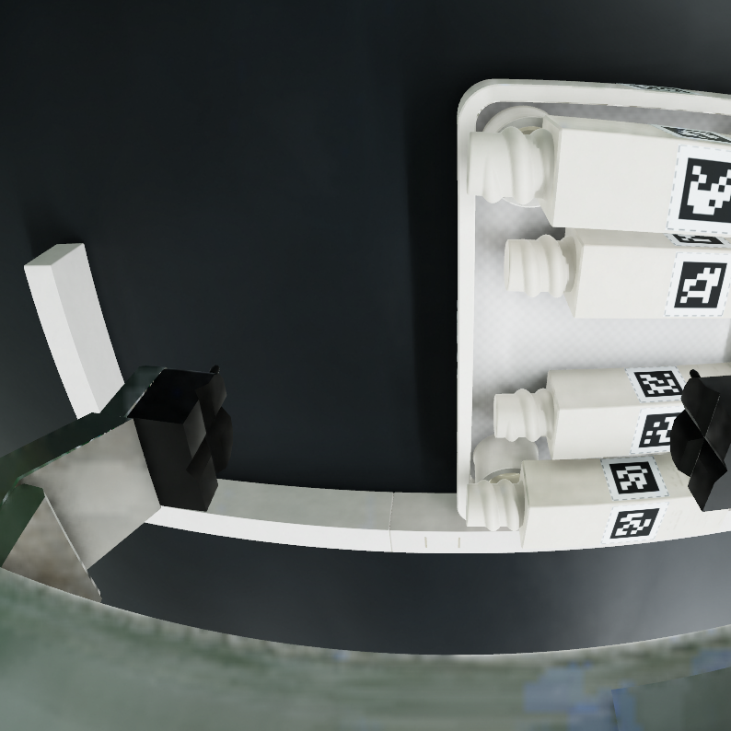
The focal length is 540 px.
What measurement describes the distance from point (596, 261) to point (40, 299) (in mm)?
251

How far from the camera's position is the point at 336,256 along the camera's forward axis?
0.750 ft

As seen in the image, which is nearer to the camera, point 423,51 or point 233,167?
point 423,51

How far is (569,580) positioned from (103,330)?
33.5cm

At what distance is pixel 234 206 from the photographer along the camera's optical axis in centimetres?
22.3

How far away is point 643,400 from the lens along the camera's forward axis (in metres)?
0.21

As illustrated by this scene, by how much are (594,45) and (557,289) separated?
9.6 cm

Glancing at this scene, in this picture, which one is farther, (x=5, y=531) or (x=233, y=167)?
(x=233, y=167)

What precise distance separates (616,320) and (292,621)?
353 mm

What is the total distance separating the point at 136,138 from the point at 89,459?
7.57 inches

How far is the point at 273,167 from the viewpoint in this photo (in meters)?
0.21

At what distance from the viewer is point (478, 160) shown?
14.4 cm

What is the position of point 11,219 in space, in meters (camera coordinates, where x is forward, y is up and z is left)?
(0.246, 0.070, 0.199)

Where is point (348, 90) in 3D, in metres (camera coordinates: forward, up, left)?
(0.188, 0.105, 0.009)

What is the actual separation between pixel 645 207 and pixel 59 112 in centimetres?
25.4

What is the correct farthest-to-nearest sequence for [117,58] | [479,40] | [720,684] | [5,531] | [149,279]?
[149,279], [117,58], [479,40], [5,531], [720,684]

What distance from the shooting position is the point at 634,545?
0.31 metres

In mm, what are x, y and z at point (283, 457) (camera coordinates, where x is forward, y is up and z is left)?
(302, -53, 47)

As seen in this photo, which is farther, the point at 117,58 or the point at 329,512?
the point at 329,512

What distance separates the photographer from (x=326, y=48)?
0.590 ft

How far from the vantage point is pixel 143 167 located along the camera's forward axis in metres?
0.22

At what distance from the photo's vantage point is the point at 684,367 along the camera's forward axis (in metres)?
0.22

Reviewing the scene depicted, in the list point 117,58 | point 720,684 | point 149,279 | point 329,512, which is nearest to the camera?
point 720,684
